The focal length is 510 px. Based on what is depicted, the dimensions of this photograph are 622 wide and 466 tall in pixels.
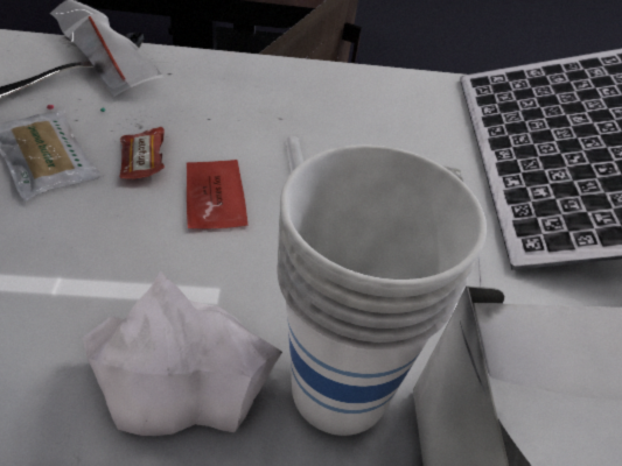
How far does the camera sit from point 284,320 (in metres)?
0.360

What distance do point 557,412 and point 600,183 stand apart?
0.997 feet

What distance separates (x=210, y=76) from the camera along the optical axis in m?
0.571

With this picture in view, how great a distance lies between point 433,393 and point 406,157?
0.450ft

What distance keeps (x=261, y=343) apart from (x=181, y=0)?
0.986 m

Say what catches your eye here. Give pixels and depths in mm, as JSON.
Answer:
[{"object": "grey upright panel", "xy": [441, 388], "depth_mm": 279}, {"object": "crumpled napkin", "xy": [151, 386], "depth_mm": 278}, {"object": "stacked paper cups", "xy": [344, 331], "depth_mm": 219}, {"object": "checkered board", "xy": [582, 136], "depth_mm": 493}]

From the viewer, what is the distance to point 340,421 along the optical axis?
290mm

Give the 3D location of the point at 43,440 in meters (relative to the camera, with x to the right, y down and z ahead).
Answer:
(-0.151, 0.118, 0.290)

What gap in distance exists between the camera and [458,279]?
20.7 cm

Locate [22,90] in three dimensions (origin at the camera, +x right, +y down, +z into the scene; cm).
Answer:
(-29.1, -14.4, 51.8)

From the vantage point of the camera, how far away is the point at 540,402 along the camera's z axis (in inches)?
8.52

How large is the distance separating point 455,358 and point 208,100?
38.9 cm

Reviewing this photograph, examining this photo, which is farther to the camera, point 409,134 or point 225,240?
point 409,134

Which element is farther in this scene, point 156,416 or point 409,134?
point 409,134

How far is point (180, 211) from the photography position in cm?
42.4

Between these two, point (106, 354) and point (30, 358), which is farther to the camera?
point (30, 358)

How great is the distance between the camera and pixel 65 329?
13.37 inches

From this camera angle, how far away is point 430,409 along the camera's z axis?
29.5 cm
